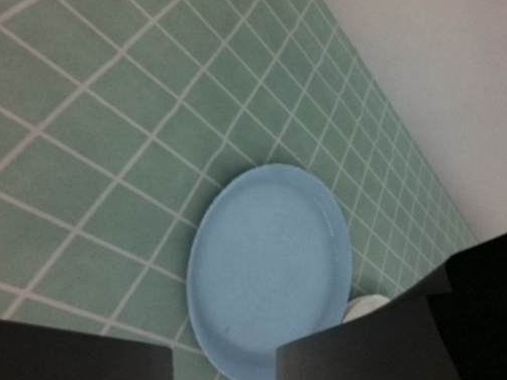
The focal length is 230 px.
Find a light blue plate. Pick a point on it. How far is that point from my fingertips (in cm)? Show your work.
Where the fingertips would meet: at (224, 362), depth ≈ 7.0 cm
Light blue plate: at (262, 272), depth ≈ 20.1 cm
Ahead = object depth - fingertip depth = 20.1 - 7.0 = 13.1 cm
Right of the fingertips ≈ 1.9 cm
Down from the fingertips ≈ 1.6 cm
Distance = sqrt(ahead^2 + right^2 + down^2) = sqrt(13.1^2 + 1.9^2 + 1.6^2) = 13.3 cm
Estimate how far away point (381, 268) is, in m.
0.32
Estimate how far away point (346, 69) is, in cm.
30.8
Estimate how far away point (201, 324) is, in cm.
16.6
